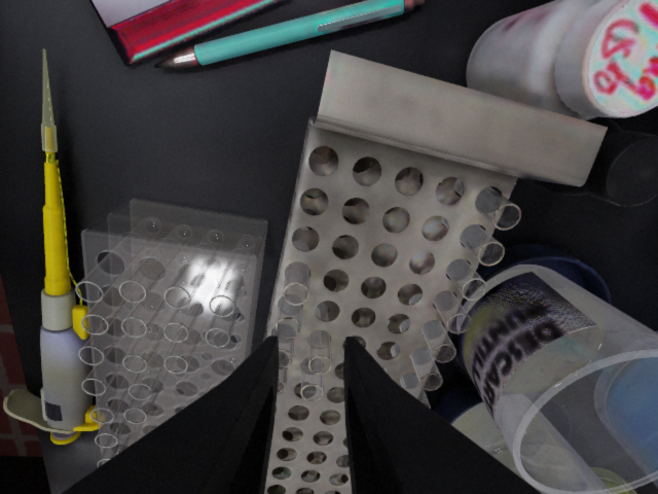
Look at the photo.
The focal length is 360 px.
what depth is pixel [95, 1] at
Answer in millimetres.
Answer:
The depth of pixel [95, 1] is 164 mm.
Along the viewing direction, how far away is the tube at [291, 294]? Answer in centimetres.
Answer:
The z-distance from the camera to the tube at [291, 294] is 16.4 cm.
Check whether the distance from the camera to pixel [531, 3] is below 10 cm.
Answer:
no
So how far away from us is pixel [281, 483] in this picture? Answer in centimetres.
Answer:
The distance between the lens and pixel [281, 483] is 23.8 cm.
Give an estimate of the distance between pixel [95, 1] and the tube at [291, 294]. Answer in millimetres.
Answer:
Measured in 3D, the distance from pixel [95, 1] to the tube at [291, 294] is 162 mm.
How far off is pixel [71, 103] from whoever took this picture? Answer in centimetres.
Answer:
Seen from the camera, pixel [71, 103] lies at a depth of 19.4 cm.
